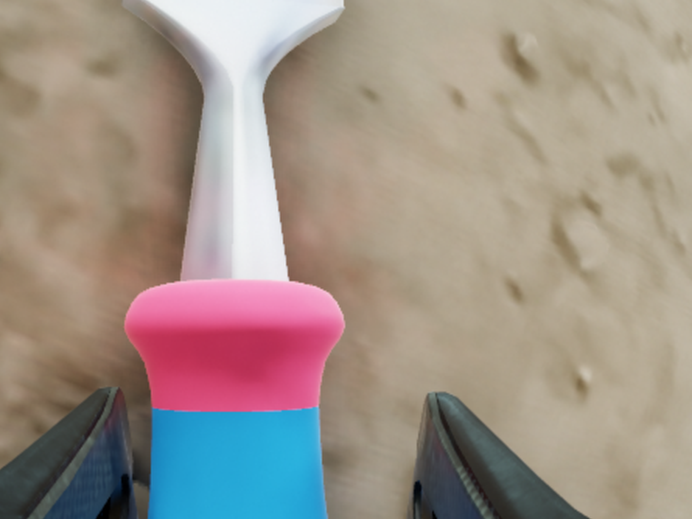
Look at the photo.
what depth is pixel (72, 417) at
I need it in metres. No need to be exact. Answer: 0.09 metres.
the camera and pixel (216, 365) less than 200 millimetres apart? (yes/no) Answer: Yes.
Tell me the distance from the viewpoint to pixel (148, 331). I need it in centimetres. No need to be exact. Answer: 9 centimetres.
